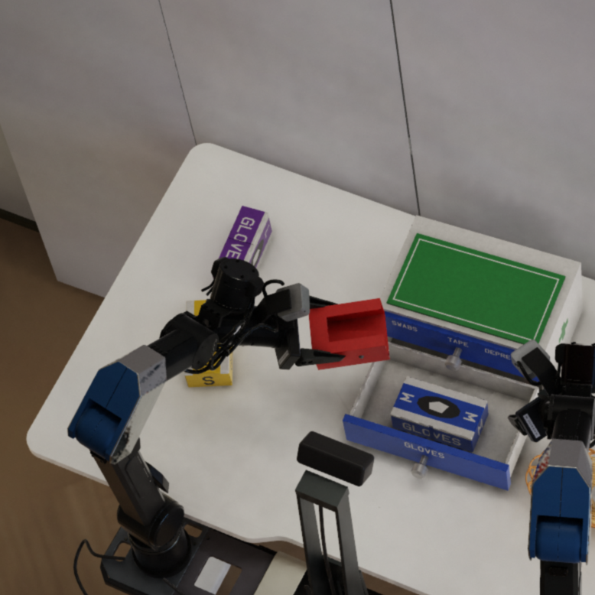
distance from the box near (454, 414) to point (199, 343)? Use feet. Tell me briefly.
A straight line from the box near (454, 414) to point (199, 343) would be 1.5 ft long.

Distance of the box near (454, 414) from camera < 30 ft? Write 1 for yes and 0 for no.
1

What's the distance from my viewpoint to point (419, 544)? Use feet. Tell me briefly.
From the lens, point (419, 544) is about 13.2 ft away.

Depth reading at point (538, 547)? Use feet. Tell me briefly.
Looking through the camera, point (538, 547) is about 11.8 ft away.

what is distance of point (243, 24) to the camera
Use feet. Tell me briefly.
From the lens, point (243, 24) is about 13.3 ft away.

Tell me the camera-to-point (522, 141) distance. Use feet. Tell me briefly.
Point (522, 141) appears at a camera distance of 13.0 ft.

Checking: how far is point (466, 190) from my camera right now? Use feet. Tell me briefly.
Relative to the camera, point (466, 190) sits at a depth of 13.7 ft.

